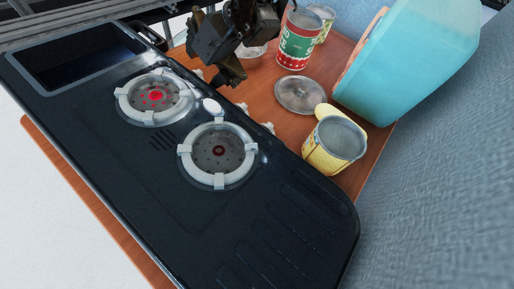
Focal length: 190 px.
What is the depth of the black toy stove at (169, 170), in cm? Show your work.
Actual size ≈ 17.2 cm
Edge pixels: (120, 223), (232, 103)
Size in the image = sqrt((232 - 120)^2 + (223 - 103)^2) = 164 px
Distance = focal length * actual size / size in the image = 190 * 17.2 / 164 = 19.9 cm
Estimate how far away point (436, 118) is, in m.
0.242
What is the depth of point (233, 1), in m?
0.170
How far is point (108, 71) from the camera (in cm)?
24.6
